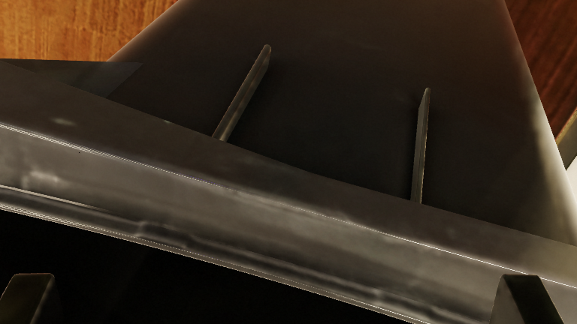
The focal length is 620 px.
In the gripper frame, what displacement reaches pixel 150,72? left 9.7 centimeters, down 8.5 centimeters, forward 31.0 centimeters
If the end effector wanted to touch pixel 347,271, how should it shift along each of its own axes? right 3.1 centimeters, down 11.1 centimeters, forward 12.5 centimeters
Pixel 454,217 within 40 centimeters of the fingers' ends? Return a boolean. true
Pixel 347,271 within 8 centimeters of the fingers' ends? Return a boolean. false
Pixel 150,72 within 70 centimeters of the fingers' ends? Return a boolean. true
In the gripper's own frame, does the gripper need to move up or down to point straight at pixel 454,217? down
